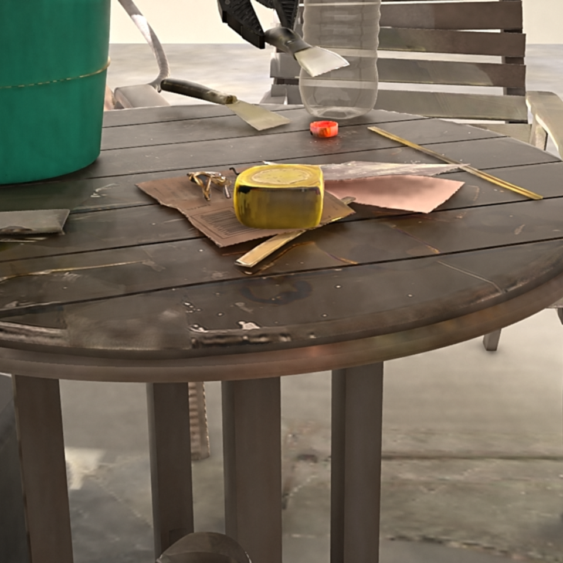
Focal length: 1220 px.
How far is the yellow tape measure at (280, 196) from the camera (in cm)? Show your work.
Actual size: about 7.6 cm
Edges: (233, 196), (322, 196)
Size in pixels = 322 - 233 = 89 px
Distance from the camera = focal length * actual size / size in pixels = 1220 * 7.6 / 89 = 104.2 cm
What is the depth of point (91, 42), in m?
1.173
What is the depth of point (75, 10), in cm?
113.8
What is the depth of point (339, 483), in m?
1.326
